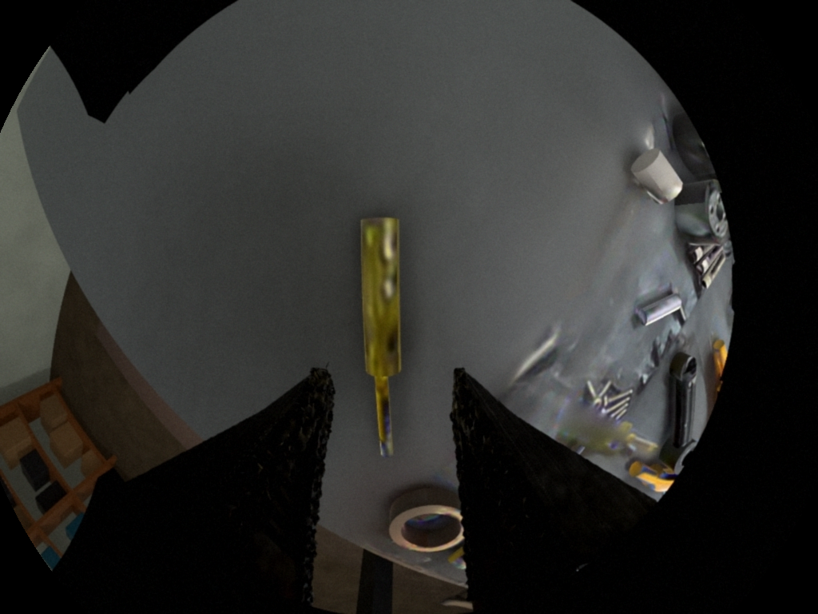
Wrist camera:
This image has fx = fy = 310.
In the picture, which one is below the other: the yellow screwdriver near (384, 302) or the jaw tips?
The jaw tips.
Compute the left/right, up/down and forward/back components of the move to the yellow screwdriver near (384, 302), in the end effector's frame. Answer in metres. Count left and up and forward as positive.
0.003, 0.015, 0.032
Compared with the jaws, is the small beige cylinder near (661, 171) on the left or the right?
right
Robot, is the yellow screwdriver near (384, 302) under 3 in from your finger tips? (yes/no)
Yes.
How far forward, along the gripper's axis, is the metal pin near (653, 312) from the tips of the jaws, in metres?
0.037
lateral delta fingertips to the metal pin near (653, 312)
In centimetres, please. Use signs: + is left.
-14.3
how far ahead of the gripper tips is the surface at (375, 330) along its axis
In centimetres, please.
2.8
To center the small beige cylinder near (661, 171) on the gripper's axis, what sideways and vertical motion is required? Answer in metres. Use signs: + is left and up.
-0.135, 0.081
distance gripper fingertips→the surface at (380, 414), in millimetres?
41
